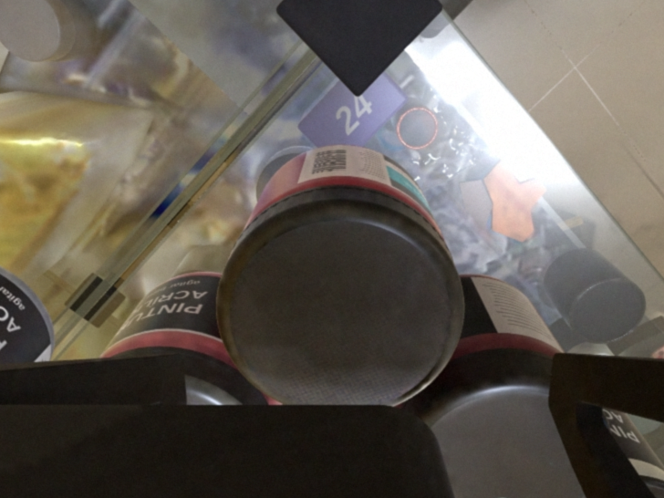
The photo places the spot at (x=306, y=247) at a depth of 13.1cm.
Relative to the camera, the spot at (x=215, y=371) sits at a depth of 15.9cm.
Checking the spot at (x=439, y=425) against the spot at (x=576, y=472), the farther from the camera turns out to be the spot at (x=439, y=425).
The distance between the lens and the spot at (x=538, y=382) is 14.7cm.
The distance from the camera to the spot at (x=339, y=236) is 13.0cm.
The distance of the spot at (x=538, y=382) from the spot at (x=339, y=236) is about 7.4cm.
Measured from the camera, the spot at (x=418, y=290) is 13.5cm away.
